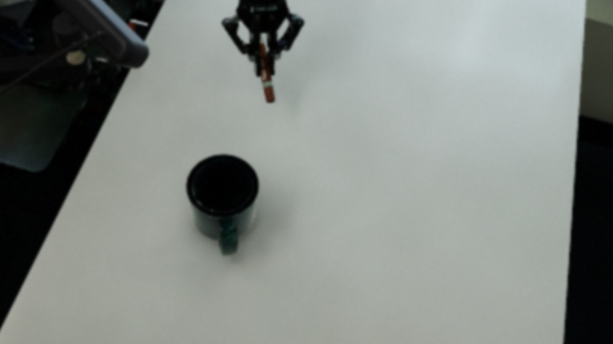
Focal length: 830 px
Q: width of the dark teal cup?
1. 76 centimetres
2. 20 centimetres
3. 10 centimetres
4. 39 centimetres
A: 3.
Q: Please tell me the depth of the dark teal cup as seen from the camera.
1. 131 centimetres
2. 79 centimetres
3. 218 centimetres
A: 1.
